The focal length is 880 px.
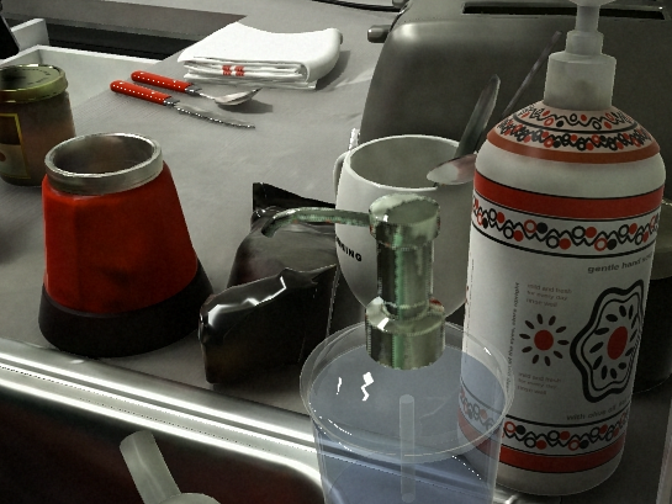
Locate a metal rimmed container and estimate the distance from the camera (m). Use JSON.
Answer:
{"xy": [107, 169], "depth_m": 0.603}

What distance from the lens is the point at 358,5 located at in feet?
4.28

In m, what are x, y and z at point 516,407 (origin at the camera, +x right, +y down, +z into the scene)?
(0.089, 0.077, 0.433)

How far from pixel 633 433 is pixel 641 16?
0.29m

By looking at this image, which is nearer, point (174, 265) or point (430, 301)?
point (430, 301)

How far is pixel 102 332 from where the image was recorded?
1.864ft

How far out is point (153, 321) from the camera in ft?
1.88

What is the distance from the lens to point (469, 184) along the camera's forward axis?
0.53 metres

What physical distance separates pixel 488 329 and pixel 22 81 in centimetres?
51.7

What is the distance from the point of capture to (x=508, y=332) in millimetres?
422

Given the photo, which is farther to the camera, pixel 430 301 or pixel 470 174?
pixel 470 174

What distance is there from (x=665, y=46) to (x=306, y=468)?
0.35 metres

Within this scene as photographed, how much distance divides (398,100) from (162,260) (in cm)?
19.2

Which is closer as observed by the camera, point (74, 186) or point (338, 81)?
point (74, 186)

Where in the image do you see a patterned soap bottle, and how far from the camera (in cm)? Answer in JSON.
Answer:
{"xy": [550, 259], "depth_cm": 39.9}

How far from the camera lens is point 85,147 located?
0.59 m

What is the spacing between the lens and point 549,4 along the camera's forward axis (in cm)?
61.7

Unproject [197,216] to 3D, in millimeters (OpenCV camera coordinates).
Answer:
(-115, -30, 746)

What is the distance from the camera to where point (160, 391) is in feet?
1.76

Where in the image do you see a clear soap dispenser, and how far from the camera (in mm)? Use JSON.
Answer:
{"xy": [413, 452], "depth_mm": 323}
